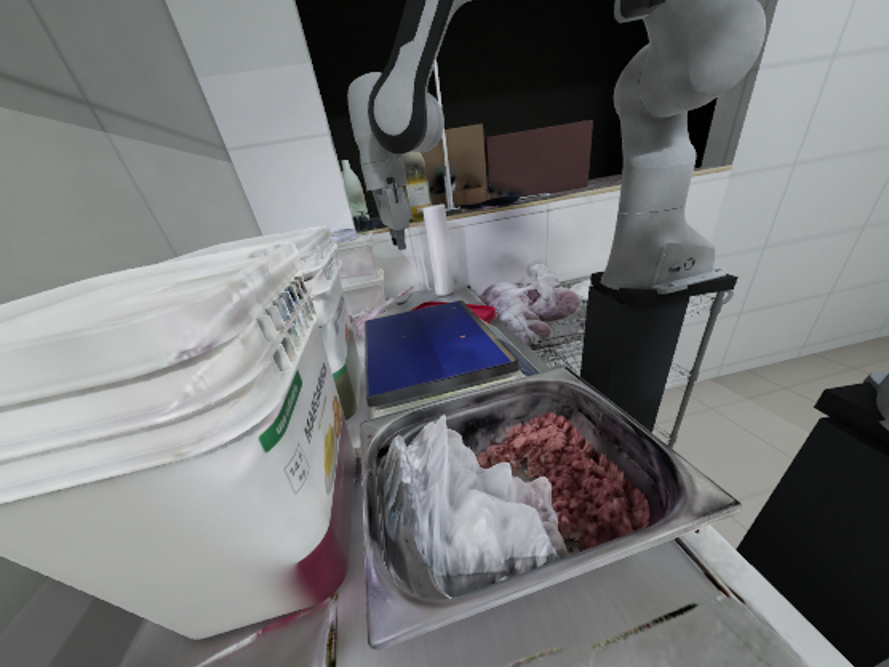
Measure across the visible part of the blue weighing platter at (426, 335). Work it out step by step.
Physical size ≈ 23.4 cm
Opposite edges: (364, 365), (494, 333)
Size in the image = √((494 - 364)² + (365 - 333)²) = 134 px
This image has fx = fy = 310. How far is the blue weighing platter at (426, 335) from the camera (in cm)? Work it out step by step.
Distance from the camera = focal length · physical size / size in the image = 310 · 23.4 / 134 = 54.1 cm
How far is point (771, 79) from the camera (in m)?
1.140
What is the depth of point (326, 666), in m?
0.285
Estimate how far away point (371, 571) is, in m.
0.259
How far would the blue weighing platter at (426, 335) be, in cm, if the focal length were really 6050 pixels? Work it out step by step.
Distance from the camera = focal length · physical size / size in the image = 6050 · 23.4 / 134 = 1056.5 cm
